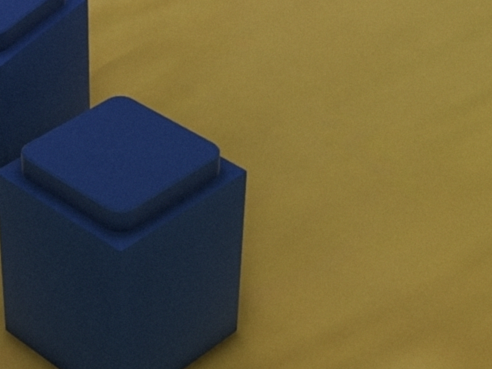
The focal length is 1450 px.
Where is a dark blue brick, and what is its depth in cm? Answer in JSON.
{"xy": [139, 208], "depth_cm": 24.4}
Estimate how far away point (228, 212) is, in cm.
26.0
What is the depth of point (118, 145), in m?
0.258
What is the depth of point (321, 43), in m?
0.364
